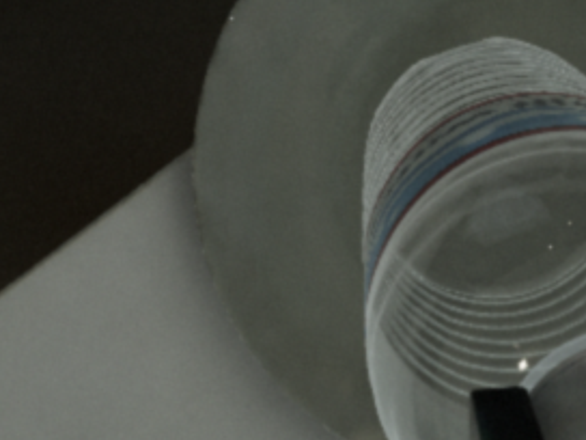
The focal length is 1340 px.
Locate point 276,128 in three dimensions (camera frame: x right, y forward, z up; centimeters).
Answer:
(-0.4, 34.2, 2.3)

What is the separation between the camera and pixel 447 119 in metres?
0.239

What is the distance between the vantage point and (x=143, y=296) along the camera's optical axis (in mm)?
373

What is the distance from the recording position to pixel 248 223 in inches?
13.59

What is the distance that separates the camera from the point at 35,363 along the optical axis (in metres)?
0.379

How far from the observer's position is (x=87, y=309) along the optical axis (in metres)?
0.374

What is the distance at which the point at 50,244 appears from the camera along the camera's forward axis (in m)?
1.151

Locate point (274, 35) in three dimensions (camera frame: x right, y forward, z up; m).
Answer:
(-0.004, 0.334, 0.046)

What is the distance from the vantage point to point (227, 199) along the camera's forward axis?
1.124ft

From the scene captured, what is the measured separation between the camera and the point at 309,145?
0.346m

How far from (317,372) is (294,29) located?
0.089m

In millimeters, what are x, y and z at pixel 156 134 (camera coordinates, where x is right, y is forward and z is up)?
(-112, 1123, 70)

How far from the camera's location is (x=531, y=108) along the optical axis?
22.1 centimetres
